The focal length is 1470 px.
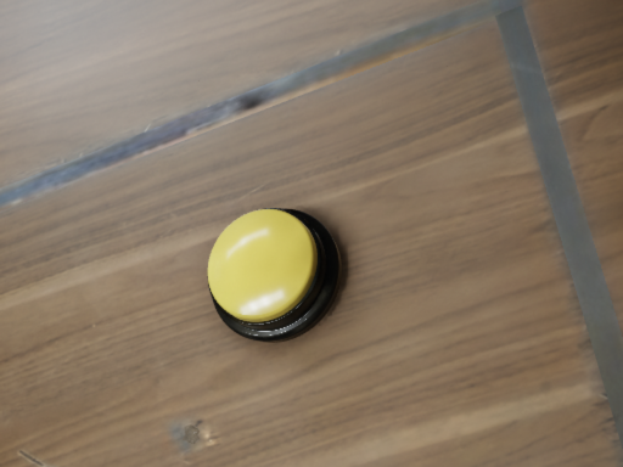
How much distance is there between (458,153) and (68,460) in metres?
0.320

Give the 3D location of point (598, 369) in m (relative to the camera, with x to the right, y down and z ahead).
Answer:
(0.164, 0.078, 0.844)

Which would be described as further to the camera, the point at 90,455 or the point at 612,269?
the point at 90,455

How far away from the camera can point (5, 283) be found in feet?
3.367

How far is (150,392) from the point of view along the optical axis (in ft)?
3.124

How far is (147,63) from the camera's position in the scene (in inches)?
41.10

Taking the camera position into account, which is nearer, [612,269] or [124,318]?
[612,269]

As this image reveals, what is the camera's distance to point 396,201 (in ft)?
3.053

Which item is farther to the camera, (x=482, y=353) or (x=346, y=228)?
(x=346, y=228)

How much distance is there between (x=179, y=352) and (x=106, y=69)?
0.747 feet

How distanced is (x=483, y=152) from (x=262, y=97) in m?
0.166

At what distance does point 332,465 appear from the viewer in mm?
886

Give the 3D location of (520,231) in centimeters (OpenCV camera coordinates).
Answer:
(12.6, -0.1, 89.1)

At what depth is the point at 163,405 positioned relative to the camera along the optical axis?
94.5 cm

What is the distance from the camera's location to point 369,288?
91.7cm

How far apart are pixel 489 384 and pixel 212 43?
0.325 meters

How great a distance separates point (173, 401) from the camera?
3.095 ft
